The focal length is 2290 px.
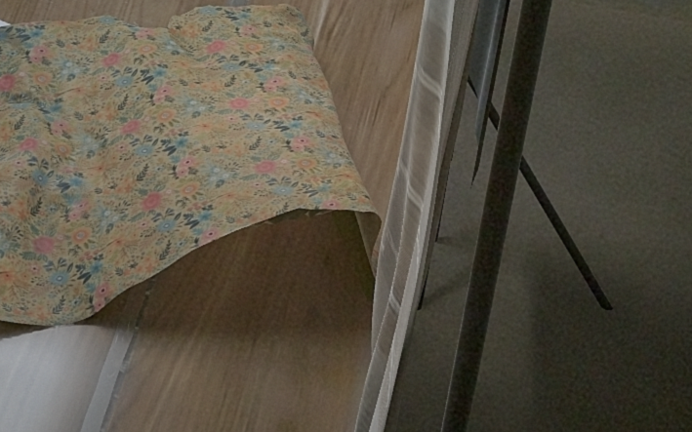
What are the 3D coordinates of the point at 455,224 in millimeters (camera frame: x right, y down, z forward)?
(180, 14, 3772)

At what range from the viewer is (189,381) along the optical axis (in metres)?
2.179

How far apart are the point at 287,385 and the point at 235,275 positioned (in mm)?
163

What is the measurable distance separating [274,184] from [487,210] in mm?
564

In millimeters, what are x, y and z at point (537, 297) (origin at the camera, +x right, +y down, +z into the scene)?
(305, 131, 3653)

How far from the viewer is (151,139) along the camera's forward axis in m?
2.340

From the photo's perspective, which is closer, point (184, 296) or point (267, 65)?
point (184, 296)

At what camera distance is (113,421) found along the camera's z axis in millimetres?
2127

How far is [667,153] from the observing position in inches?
156.82

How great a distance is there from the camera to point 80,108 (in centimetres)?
240.5

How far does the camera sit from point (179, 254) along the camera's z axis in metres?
2.204

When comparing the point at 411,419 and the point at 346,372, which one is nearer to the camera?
the point at 346,372

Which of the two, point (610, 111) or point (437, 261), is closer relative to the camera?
point (437, 261)

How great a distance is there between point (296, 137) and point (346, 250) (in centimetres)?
12.9

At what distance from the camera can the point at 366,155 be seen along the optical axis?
247.6cm

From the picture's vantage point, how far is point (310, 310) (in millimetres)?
2275

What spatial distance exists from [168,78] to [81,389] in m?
0.402
